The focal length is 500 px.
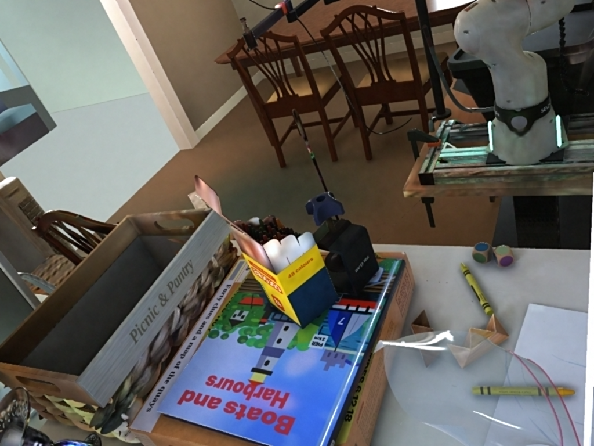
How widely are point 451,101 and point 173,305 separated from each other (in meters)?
1.31

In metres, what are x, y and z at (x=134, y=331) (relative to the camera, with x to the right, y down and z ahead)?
(-0.187, 0.124, 0.571)

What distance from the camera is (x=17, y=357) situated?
2.097 feet

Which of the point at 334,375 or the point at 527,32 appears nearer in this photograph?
the point at 334,375

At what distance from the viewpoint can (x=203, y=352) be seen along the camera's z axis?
1.897 ft

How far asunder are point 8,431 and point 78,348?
0.848 feet

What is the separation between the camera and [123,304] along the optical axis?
784 millimetres

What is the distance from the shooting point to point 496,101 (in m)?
1.16

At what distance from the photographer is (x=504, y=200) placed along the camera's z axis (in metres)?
2.08

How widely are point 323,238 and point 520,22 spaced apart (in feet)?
2.43

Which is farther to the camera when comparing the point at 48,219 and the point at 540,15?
the point at 48,219

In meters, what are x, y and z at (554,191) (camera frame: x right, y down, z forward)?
(0.594, -0.071, 1.145)

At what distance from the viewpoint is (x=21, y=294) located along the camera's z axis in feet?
2.57

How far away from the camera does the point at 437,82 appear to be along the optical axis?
1.50 m

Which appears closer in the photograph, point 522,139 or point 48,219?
point 522,139

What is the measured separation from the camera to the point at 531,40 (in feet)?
4.20

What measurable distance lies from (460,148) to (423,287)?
2.601 feet
